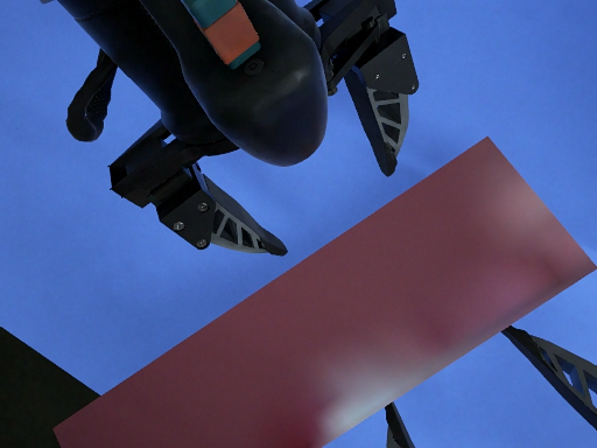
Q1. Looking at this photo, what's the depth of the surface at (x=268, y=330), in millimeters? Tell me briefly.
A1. It's about 207 mm away.

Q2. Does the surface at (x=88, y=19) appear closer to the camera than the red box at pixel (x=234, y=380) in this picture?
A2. yes

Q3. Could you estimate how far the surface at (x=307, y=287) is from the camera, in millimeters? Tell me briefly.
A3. Maybe 207 mm.

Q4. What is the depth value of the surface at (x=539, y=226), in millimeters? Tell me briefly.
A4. About 195 mm from the camera.

